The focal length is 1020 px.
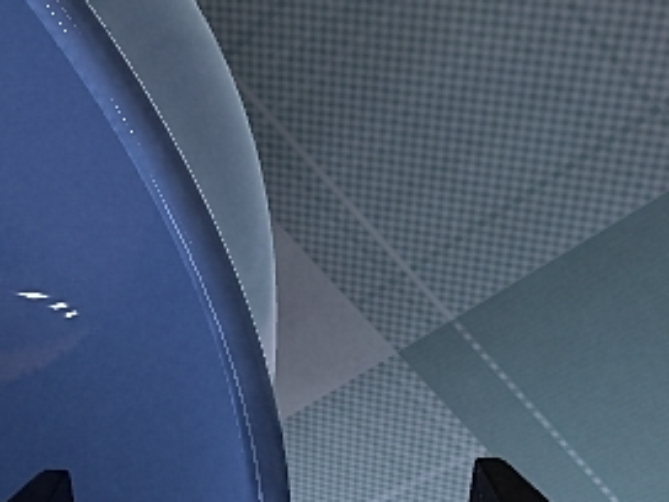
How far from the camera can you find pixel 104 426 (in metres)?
0.185

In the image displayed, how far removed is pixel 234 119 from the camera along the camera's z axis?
118 mm

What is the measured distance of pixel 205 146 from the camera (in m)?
0.101

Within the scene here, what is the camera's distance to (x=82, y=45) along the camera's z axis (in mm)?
75

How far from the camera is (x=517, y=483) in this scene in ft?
0.336

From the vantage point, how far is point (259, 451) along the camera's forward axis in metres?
0.090

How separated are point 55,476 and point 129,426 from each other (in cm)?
7.4

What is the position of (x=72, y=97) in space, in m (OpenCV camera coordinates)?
(-0.045, -0.026, 0.174)

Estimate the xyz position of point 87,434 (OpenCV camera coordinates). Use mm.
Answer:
(-46, 34, 186)

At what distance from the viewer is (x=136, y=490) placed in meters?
0.170

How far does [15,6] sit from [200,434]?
7.7cm

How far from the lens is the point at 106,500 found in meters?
0.174

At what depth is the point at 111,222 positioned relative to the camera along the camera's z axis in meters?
0.184

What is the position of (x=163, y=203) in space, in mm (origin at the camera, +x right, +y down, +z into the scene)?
(-13, -4, 80)

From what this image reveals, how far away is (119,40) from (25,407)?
12.5cm
